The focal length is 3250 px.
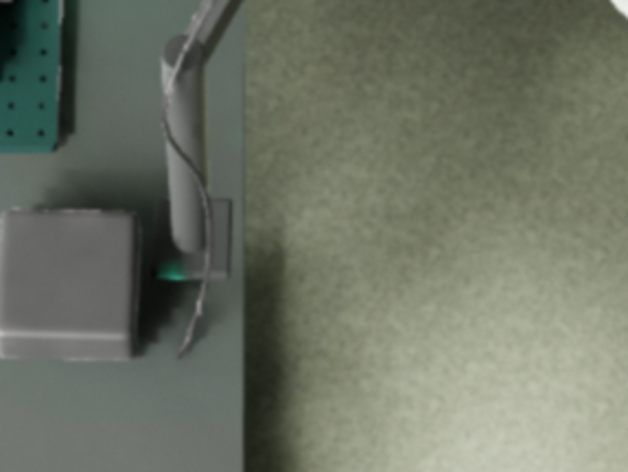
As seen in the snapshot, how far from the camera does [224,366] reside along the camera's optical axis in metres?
2.625

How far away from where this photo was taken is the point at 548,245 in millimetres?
3711

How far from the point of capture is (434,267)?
12.132ft

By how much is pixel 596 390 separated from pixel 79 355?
1.142m

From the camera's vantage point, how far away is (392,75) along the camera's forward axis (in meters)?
3.805

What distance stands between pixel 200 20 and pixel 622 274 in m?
1.423

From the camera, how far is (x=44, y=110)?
2.709 m

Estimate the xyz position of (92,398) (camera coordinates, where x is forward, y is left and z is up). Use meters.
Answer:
(2.612, 0.177, -0.131)

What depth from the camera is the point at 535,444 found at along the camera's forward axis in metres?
3.604

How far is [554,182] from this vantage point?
12.289 ft

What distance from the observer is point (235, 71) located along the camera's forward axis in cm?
274.1

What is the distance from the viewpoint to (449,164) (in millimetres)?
3755

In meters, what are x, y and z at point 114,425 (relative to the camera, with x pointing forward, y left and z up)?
(2.602, 0.159, -0.151)

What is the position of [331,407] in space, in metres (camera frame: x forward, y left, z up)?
(3.622, -0.020, -0.191)
